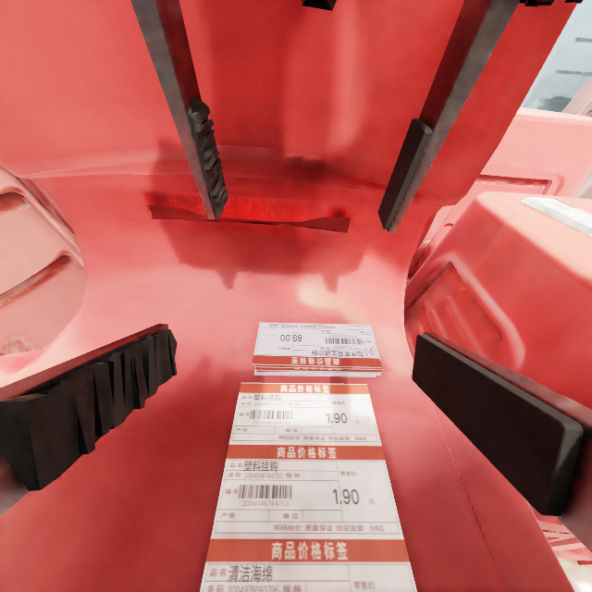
How far does point column 296, row 437 lie from the point of view of this shot? Give it in cm. Leave out the unit.
Answer: 13.4
Estimate how far from the lens the white label at pixel column 338, row 346 is. Give it in cm. Leave out the unit.
Answer: 16.6
Estimate the camera's range to point column 229, row 415. Give it in cm. Leave out the unit.
Answer: 14.6
Depth estimate for point column 320, row 119, please. Give it in cm. Leave out the unit.
Answer: 16.6
From where the camera stands, is point column 223, row 473 or point column 189, row 256 closer?
Answer: point column 223, row 473
From the white label at pixel column 338, row 346, how far is point column 320, row 119? Give it in cm. Leave out the unit.
Answer: 17.4
Depth to point column 511, row 45, please. Give it in cm. Leave out the unit.
Answer: 10.7
Need depth of point column 398, row 443 from the camera. Give it in cm. Leave out the unit.
Answer: 13.6
